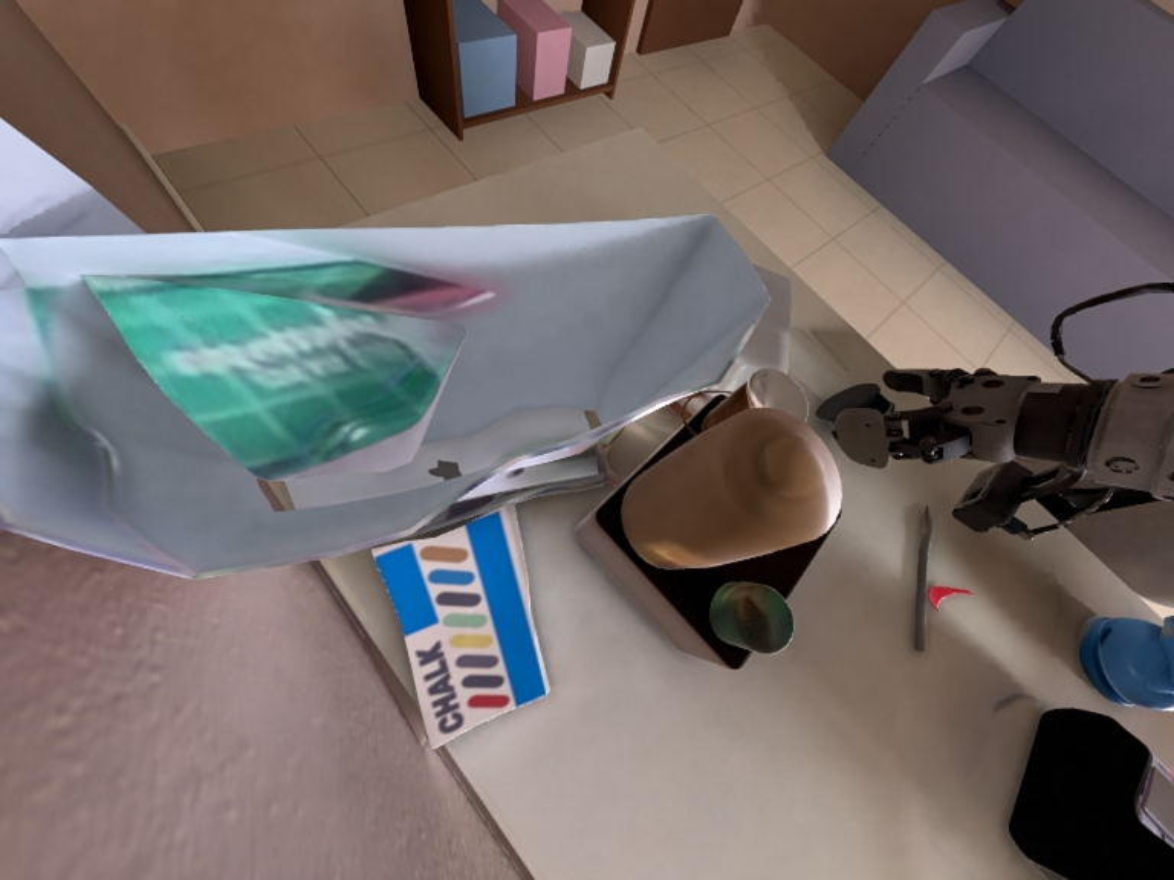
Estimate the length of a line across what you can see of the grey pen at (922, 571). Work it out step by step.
Actual size ≈ 14.8 cm
Edges: (917, 650), (927, 505)
Apparent size = √((927 − 917)² + (650 − 505)²) = 145 px
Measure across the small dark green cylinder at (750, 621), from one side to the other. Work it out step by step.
Actual size ≈ 3.6 cm
Edges: (742, 647), (762, 585)
Apparent size = √((762 − 742)² + (647 − 585)²) = 65 px
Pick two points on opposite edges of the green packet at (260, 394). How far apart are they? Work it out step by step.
Actual size ≈ 5.3 cm
Edges: (249, 472), (275, 296)
Apparent size = √((275 − 249)² + (472 − 296)²) = 178 px
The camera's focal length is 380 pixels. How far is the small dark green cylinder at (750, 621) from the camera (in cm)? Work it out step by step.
Depth = focal length × actual size / apparent size = 380 × 3.6 / 65 = 21.0 cm
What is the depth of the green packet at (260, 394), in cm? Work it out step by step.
Depth = focal length × actual size / apparent size = 380 × 5.3 / 178 = 11.3 cm
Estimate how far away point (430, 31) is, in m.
1.344
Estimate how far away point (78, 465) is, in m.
0.107
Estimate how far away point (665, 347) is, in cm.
18.0
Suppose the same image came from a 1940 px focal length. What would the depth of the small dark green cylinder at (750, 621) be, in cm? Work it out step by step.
Depth = focal length × actual size / apparent size = 1940 × 3.6 / 65 = 107.4 cm
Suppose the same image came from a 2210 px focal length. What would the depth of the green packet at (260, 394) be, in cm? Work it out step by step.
Depth = focal length × actual size / apparent size = 2210 × 5.3 / 178 = 65.8 cm
